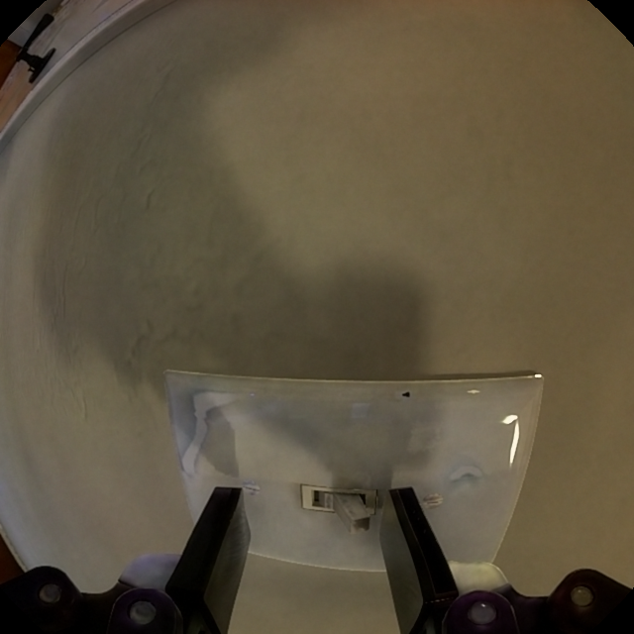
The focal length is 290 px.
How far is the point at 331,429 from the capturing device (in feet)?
0.252

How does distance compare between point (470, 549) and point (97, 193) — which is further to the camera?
point (97, 193)

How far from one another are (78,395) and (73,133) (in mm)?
174

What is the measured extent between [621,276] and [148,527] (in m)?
0.244

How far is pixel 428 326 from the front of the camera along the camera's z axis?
0.255ft

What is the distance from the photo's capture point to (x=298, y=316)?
86 mm

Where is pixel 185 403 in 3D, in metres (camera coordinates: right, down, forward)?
(-0.045, 0.029, 0.088)

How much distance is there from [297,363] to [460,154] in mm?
84

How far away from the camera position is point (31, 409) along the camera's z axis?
0.135m

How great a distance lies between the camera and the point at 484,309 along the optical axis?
0.074 meters

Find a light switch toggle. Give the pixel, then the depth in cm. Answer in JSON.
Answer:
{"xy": [354, 513], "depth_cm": 6.8}

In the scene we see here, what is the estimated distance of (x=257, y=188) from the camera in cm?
8.8

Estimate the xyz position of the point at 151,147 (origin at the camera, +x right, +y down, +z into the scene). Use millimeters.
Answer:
(-75, -77, 99)

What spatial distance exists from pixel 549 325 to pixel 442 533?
0.077m

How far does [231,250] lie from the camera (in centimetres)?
9.0

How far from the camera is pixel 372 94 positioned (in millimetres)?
78

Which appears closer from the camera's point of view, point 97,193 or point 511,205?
point 511,205
